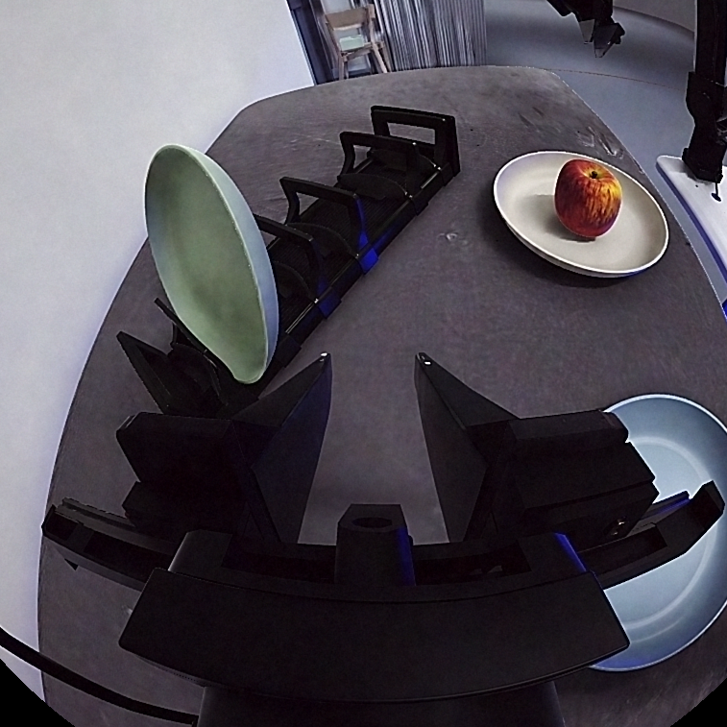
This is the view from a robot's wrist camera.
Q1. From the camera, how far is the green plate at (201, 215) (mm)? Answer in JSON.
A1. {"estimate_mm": 231}

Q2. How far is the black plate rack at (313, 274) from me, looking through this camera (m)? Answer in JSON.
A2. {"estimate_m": 0.284}

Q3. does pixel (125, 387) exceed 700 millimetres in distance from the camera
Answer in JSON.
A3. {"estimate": false}

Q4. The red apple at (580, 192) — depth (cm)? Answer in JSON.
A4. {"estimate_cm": 23.6}

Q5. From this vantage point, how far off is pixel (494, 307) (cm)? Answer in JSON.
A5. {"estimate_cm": 27.6}

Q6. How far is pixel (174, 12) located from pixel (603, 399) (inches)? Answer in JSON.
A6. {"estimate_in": 36.7}

